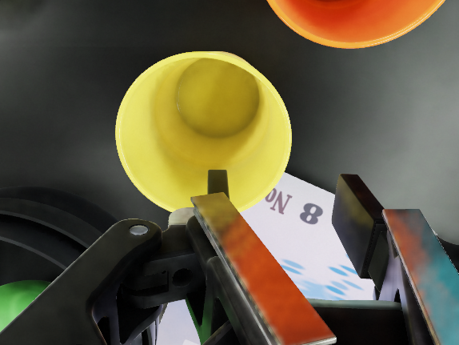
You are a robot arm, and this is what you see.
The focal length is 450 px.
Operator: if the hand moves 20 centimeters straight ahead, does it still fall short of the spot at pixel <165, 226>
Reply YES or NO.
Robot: NO
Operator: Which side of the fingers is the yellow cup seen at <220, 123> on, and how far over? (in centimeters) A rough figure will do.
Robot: Something like 2 centimeters to the left.
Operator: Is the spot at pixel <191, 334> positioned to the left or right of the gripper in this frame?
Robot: The spot at pixel <191, 334>? left.
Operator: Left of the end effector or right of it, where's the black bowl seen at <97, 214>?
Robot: Should be left.
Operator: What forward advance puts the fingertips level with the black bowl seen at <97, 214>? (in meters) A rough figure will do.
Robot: About 0.08 meters, forward only.
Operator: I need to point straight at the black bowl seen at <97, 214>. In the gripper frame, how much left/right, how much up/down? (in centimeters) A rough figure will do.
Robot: It's 9 centimeters to the left and 5 centimeters down.
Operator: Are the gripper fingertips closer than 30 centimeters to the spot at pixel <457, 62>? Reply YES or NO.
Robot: YES
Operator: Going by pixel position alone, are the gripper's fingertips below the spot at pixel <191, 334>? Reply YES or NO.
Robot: NO.
